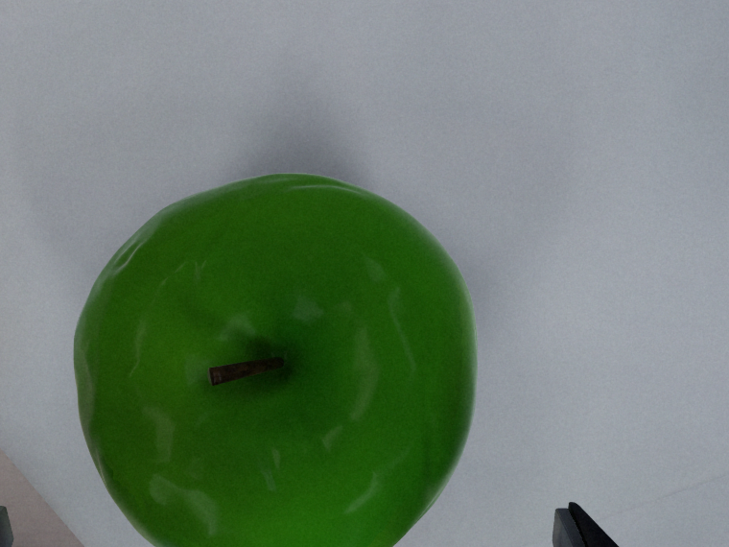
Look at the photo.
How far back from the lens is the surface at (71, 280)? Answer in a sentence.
The distance from the camera to the surface at (71, 280) is 17.4 centimetres.

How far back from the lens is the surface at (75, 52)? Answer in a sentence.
The distance from the camera to the surface at (75, 52) is 15.1 centimetres.

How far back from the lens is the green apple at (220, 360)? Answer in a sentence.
The distance from the camera to the green apple at (220, 360) is 10.8 centimetres.

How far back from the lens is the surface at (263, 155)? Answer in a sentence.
The distance from the camera to the surface at (263, 155) is 16.2 centimetres.

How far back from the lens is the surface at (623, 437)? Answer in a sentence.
The distance from the camera to the surface at (623, 437) is 20.2 centimetres.

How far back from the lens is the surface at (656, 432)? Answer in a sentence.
The distance from the camera to the surface at (656, 432) is 20.1 centimetres.

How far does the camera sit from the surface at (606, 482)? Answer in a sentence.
The distance between the lens and the surface at (606, 482) is 20.9 centimetres.

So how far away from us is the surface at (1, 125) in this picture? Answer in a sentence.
From the viewpoint of this photo, the surface at (1, 125) is 15.7 centimetres away.

